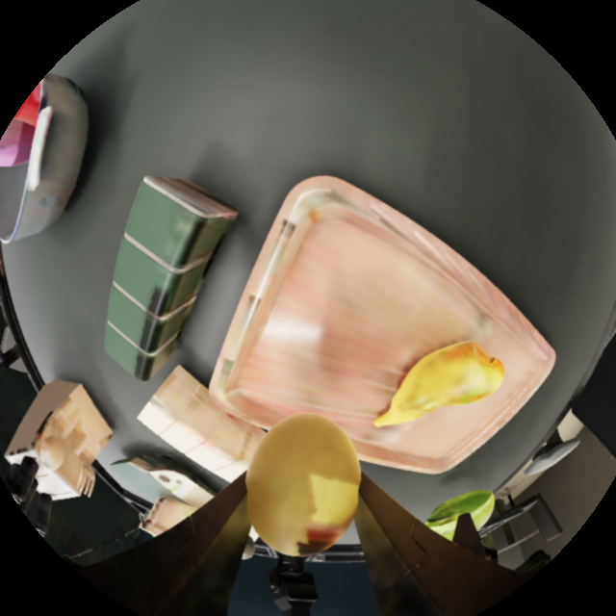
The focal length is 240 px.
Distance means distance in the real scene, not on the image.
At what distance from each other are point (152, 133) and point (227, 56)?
58mm

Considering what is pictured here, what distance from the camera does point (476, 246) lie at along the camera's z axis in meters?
0.100

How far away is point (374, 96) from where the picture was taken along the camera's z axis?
0.077m

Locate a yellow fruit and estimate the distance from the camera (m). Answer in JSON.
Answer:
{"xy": [298, 474], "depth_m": 0.059}

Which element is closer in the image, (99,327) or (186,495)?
(99,327)

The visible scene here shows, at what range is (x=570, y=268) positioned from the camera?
0.307 feet

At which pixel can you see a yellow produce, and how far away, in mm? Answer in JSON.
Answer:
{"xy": [443, 379], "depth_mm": 98}

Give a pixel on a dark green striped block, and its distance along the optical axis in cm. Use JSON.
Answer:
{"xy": [153, 315], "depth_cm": 8.8}

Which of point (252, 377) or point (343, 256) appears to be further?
point (252, 377)

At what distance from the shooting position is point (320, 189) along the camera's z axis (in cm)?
8.8

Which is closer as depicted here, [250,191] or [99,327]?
[250,191]

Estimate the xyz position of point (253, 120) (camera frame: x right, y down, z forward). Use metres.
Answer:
(-0.025, -0.086, 0.086)

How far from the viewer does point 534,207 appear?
85mm

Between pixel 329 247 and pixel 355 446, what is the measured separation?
0.138m

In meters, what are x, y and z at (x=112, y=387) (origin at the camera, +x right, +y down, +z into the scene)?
(-0.187, 0.076, 0.169)

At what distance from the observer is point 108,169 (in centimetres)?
9.5

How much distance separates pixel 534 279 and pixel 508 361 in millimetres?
58

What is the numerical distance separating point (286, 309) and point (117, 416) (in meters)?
0.241

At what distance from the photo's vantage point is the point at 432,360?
0.106 metres

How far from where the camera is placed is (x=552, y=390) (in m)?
0.134
